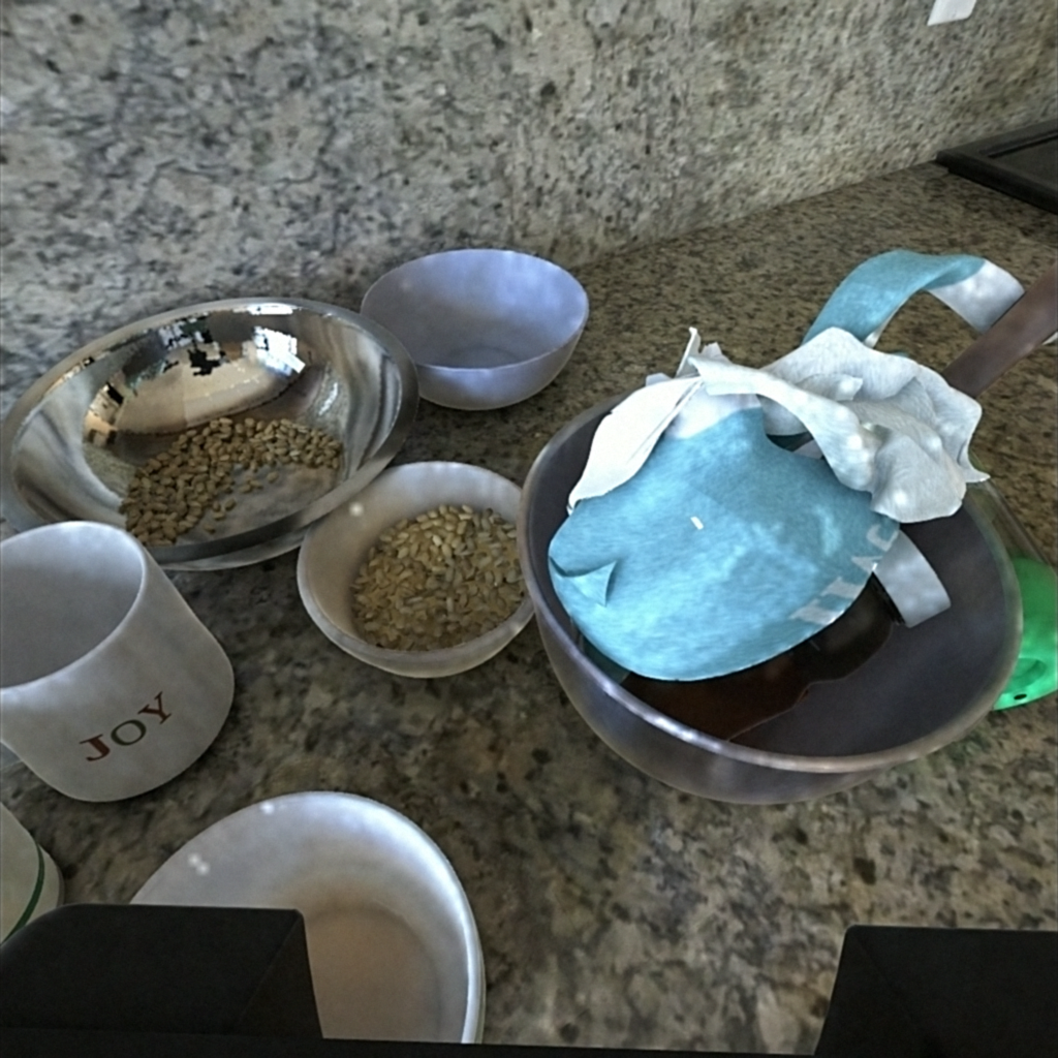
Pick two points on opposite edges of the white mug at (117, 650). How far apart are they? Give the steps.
Physical size ~ 12.6 cm
Edges: (117, 527), (117, 799)
Size in the image = 799 - 527 = 272 px
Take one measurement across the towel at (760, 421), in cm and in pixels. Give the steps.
Physical size ~ 10.5 cm
Edges: (689, 342), (882, 557)
Size in the image = sqrt((882 - 689)**2 + (557 - 342)**2) = 289 px
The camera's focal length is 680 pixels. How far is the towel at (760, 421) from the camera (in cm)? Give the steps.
Depth = focal length * physical size / size in the image = 680 * 10.5 / 289 = 24.7 cm
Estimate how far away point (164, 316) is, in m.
0.472
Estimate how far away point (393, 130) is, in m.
0.497
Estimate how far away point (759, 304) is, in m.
0.626
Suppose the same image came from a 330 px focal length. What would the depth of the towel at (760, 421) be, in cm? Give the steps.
Depth = focal length * physical size / size in the image = 330 * 10.5 / 289 = 12.0 cm
